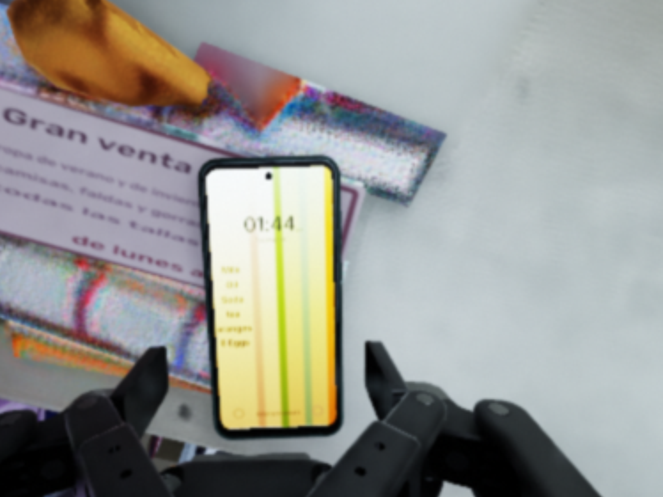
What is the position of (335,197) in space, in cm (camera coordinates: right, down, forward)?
(-0.1, -3.0, 18.7)

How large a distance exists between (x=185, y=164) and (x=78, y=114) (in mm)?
66

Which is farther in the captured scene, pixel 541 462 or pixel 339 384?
pixel 339 384

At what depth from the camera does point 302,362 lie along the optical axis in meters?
0.202

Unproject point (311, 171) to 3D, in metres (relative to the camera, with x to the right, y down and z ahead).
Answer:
(-0.015, -0.044, 0.182)

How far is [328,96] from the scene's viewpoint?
0.187 metres

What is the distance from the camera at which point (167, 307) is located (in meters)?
0.194

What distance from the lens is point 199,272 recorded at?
19.2cm

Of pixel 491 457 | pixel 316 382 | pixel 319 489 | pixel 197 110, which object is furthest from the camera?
pixel 316 382

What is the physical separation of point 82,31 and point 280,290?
0.554 ft

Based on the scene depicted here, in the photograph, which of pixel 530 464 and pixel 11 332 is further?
pixel 11 332

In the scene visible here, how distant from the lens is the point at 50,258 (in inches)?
6.94

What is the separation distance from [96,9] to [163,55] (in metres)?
0.035

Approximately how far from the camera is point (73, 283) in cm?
18.1

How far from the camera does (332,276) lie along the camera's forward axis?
0.640 feet

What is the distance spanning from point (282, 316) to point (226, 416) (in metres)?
0.072

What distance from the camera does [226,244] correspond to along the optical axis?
0.181 metres

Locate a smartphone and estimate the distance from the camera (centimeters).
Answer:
[296, 348], 20.0 centimeters
